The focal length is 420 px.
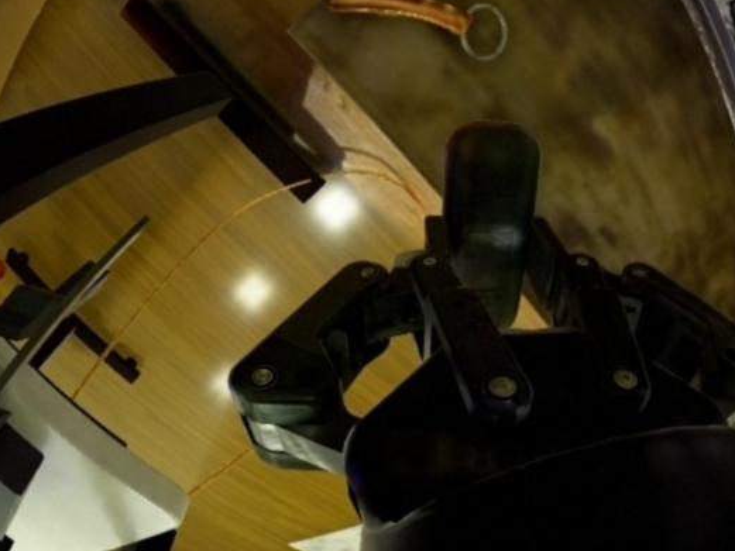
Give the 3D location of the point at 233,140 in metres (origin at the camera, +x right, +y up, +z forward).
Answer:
(-0.328, 0.323, 0.948)

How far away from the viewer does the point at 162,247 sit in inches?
43.97

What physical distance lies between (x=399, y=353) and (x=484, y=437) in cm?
118.0

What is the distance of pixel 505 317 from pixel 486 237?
0.130 feet

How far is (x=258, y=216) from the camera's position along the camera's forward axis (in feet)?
3.427

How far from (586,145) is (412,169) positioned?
31.18 inches

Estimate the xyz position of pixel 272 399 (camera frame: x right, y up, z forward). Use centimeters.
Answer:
(-1.9, -2.4, 7.9)

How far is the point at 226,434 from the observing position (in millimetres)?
1524

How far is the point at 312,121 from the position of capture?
35.97 inches

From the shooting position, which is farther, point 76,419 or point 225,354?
point 225,354

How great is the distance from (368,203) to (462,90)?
834 mm

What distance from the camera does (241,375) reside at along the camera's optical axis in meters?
0.084

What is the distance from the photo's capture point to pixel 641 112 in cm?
16.8

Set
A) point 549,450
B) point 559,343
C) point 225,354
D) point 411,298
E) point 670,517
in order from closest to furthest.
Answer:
point 670,517
point 549,450
point 559,343
point 411,298
point 225,354

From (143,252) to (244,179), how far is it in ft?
1.392

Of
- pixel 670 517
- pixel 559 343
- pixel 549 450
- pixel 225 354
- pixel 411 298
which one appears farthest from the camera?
pixel 225 354

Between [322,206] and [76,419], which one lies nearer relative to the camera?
[76,419]

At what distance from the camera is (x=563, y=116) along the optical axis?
0.575 ft

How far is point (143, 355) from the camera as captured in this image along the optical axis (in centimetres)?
135.1

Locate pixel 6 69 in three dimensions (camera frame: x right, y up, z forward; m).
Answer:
(-1.135, 0.607, 0.850)

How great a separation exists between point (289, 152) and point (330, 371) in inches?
34.03

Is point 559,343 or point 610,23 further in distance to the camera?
point 610,23

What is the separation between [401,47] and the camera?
0.551 feet
